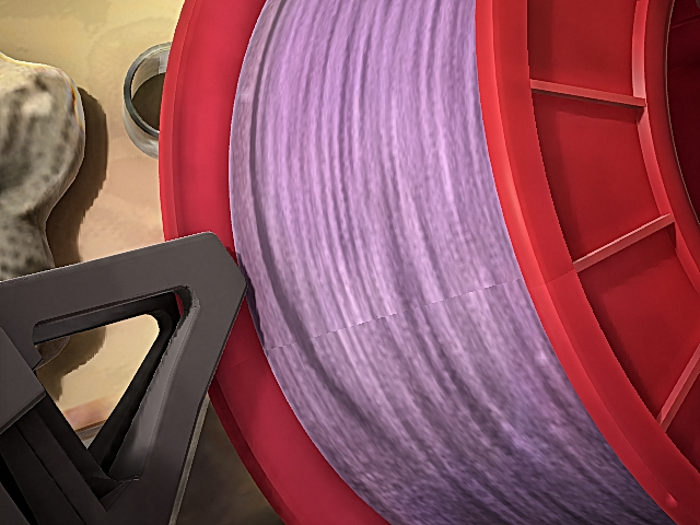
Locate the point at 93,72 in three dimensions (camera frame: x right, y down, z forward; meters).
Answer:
(-0.082, -0.061, 0.851)

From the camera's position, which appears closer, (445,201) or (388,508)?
(445,201)

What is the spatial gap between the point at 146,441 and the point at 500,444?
2.80 inches

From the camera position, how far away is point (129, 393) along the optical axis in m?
0.550

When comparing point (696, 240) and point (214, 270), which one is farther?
point (214, 270)

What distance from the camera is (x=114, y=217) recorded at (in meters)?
0.842

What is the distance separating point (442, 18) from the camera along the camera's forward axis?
523 mm

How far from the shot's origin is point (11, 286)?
50.4cm

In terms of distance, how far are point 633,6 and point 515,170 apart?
0.181ft

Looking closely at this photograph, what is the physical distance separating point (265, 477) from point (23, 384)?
0.090 metres

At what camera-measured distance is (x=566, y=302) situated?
482 mm

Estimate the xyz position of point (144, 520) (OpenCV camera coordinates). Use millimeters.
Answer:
(-39, 49, 508)

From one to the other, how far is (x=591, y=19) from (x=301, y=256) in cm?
8.1

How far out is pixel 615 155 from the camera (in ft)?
1.653

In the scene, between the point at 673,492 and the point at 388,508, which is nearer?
the point at 673,492

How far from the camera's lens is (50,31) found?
853 millimetres

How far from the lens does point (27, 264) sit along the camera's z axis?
0.798m
